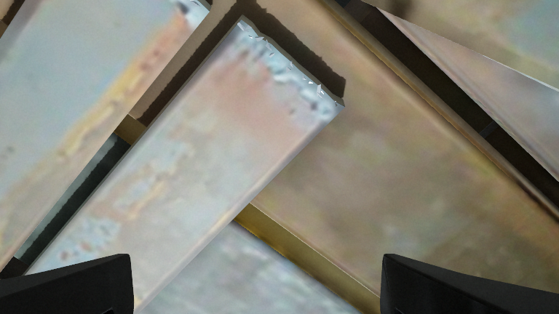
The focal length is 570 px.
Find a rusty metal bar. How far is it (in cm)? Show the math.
Position in the image: (261, 113)
Edge pixels: (131, 144), (227, 225)
Span in the image = √((227 − 131)² + (225 − 144)²) = 126 px
Actual span ≈ 4.3 cm
Depth = focal length × actual span / span in the image = 570 × 4.3 / 126 = 19.5 cm
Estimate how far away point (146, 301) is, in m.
0.215
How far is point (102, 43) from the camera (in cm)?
17.0
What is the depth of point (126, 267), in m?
0.125
